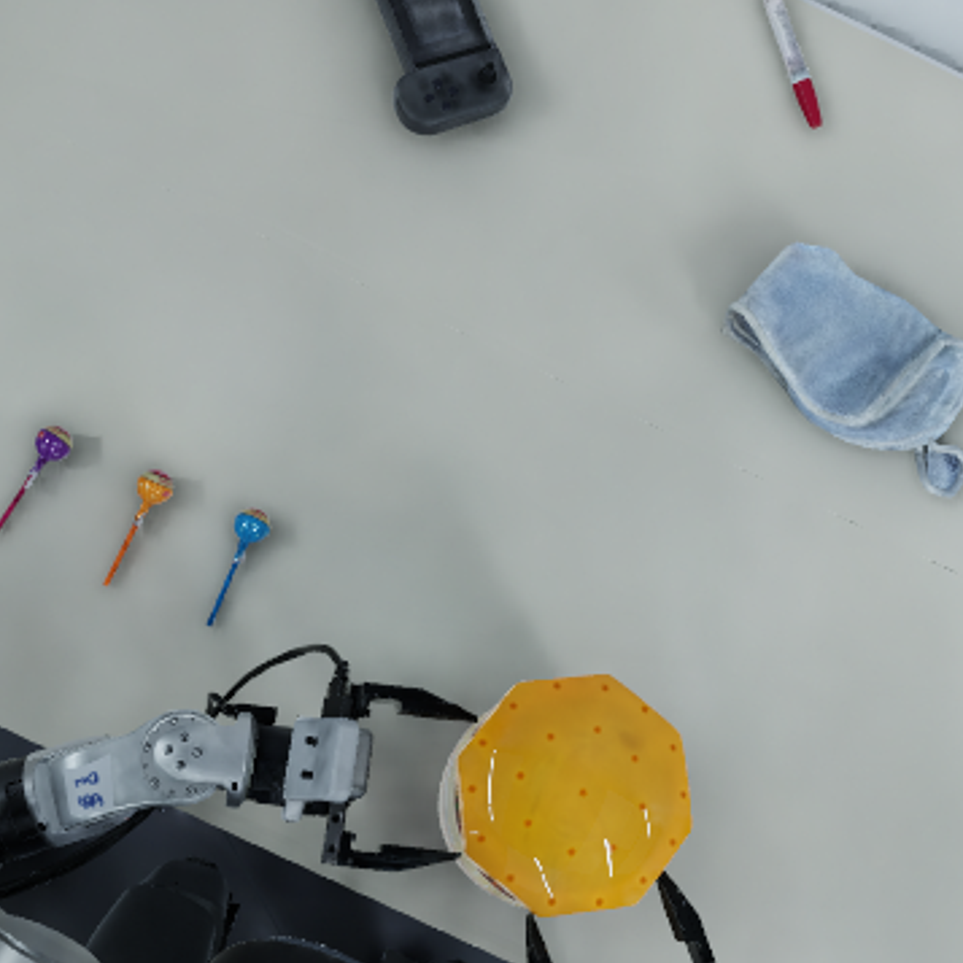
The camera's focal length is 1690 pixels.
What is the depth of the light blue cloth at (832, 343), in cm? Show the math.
Real size ~ 20.0 cm
Edge pixels: (750, 287), (949, 423)
Size in pixels = sqrt((949 - 750)**2 + (423 - 287)**2) = 241 px
Distance from the camera = focal length * real size / size in pixels = 1690 * 20.0 / 241 = 140.2 cm
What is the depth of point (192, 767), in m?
1.03
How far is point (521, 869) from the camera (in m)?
1.02
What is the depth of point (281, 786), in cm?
105.2
